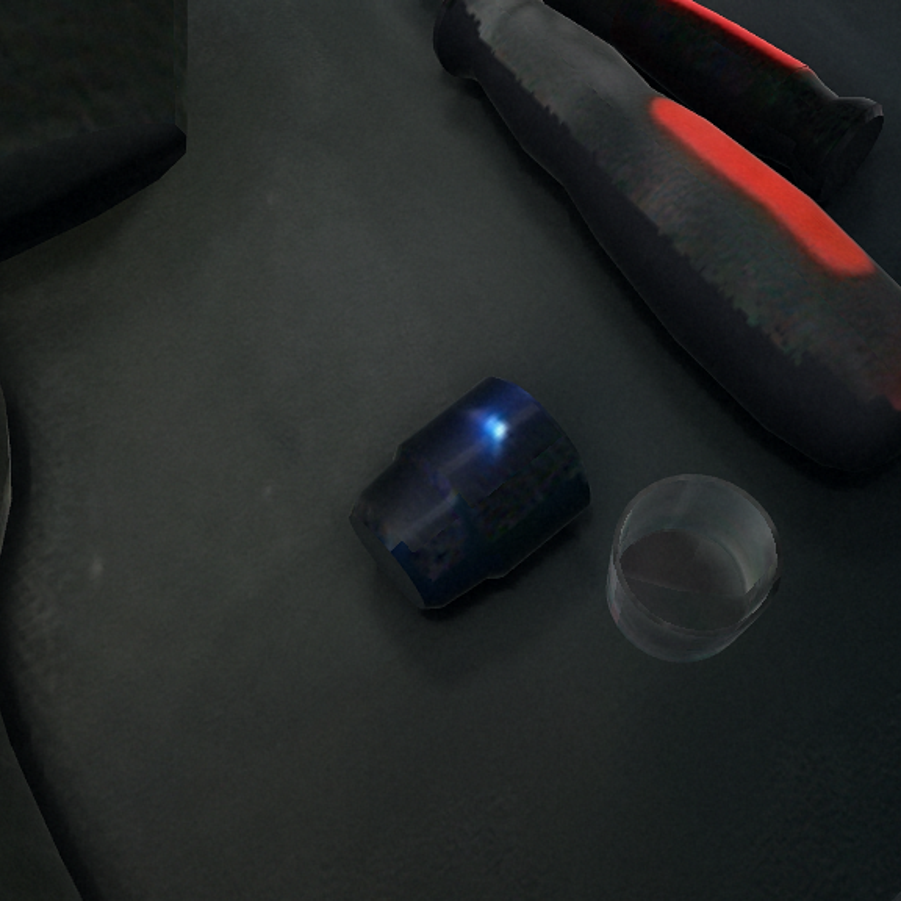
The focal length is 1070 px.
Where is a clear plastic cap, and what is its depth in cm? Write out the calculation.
Pixel: (692, 604)
Edge pixels: (621, 631), (754, 499)
Span in pixels = √((754 - 621)² + (631 - 499)²) = 187 px
True span ≈ 2.6 cm
Distance = focal length × true span / span in pixels = 1070 × 2.6 / 187 = 14.9 cm
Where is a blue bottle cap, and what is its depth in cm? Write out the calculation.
Pixel: (521, 473)
Edge pixels: (380, 567), (558, 425)
Span in pixels = √((558 - 380)² + (567 - 425)²) = 228 px
True span ≈ 3.1 cm
Distance = focal length × true span / span in pixels = 1070 × 3.1 / 228 = 14.5 cm
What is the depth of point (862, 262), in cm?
14.8
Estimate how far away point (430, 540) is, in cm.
13.5
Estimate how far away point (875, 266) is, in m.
0.149
